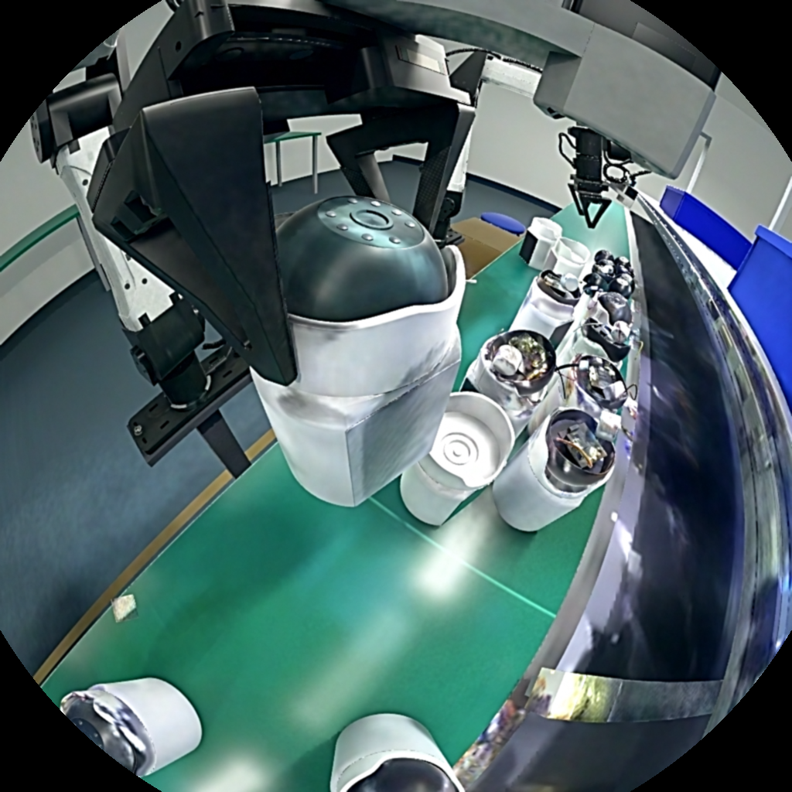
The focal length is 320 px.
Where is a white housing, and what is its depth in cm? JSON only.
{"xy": [388, 401], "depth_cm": 11.2}
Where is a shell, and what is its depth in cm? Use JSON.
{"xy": [604, 388], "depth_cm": 29.0}
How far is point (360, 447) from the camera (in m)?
0.120
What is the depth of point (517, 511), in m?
0.301
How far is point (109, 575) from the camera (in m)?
0.708
